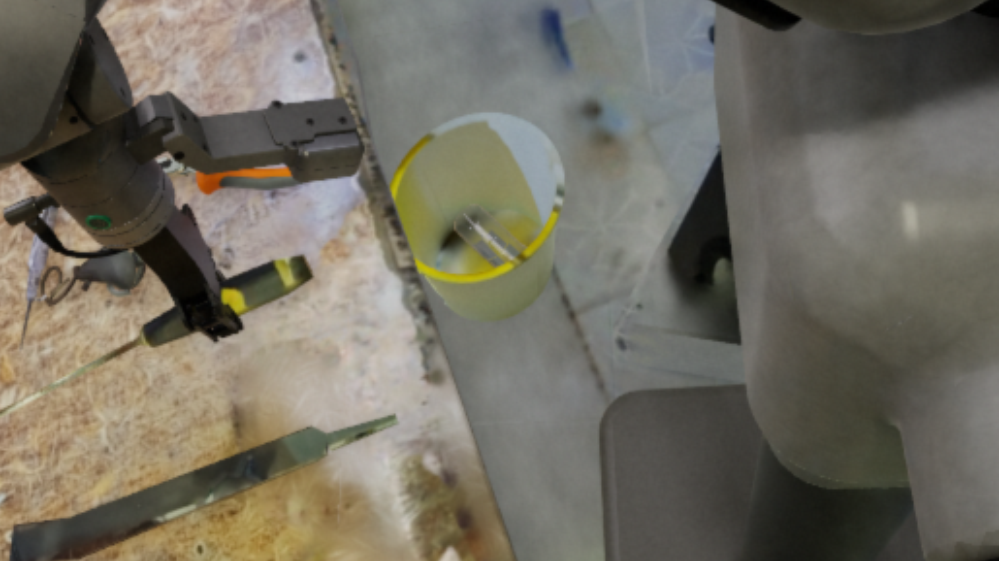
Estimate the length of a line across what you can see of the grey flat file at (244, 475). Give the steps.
Real span ≈ 28.9 cm
Edge pixels: (9, 554), (387, 428)
Span in pixels = √((387 − 9)² + (554 − 428)²) = 398 px
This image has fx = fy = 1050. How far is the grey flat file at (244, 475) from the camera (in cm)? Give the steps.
Distance from the camera = focal length × real span / span in pixels = 1050 × 28.9 / 398 = 76.2 cm
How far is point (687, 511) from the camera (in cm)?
132.5
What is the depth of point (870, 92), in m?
0.328
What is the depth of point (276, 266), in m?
0.724
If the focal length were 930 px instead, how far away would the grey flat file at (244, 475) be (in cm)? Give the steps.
Distance from the camera = focal length × real span / span in pixels = 930 × 28.9 / 398 = 67.5 cm
